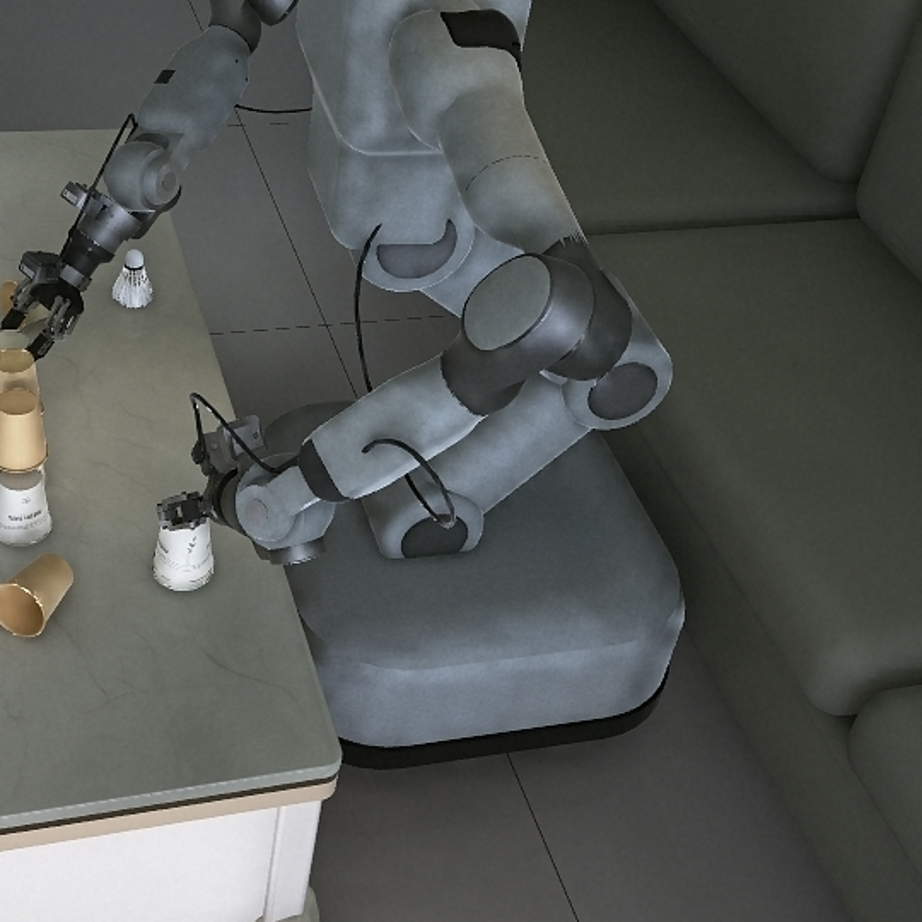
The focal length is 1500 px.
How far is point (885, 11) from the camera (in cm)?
255.9
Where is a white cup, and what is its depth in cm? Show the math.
Pixel: (16, 507)
Edges: (18, 472), (21, 546)
Apparent span = √((21 − 18)² + (546 − 472)²) = 74 px
Real span ≈ 9.3 cm
Distance from the camera = focal length × real span / apparent span = 1500 × 9.3 / 74 = 188.5 cm
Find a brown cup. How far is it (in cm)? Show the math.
Pixel: (28, 451)
Edges: (18, 388), (18, 472)
Apparent span = 472 − 388 = 84 px
Real span ≈ 10.3 cm
Distance from the camera = focal length × real span / apparent span = 1500 × 10.3 / 84 = 183.9 cm
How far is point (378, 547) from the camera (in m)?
2.143
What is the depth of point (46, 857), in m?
1.634
